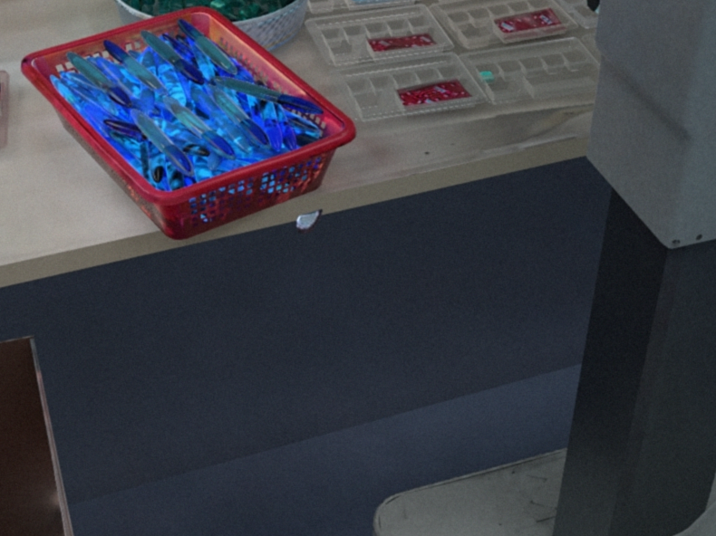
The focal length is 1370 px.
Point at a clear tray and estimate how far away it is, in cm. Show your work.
Pixel: (345, 48)
Edges: (315, 44), (441, 27)
Apparent size = √((441 − 315)² + (44 − 27)²) = 127 px
True size ≈ 15.1 cm
Distance = focal length × true size / apparent size = 1370 × 15.1 / 127 = 162.9 cm
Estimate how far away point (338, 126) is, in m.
1.338
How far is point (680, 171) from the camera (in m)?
1.138
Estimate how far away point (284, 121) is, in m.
1.340
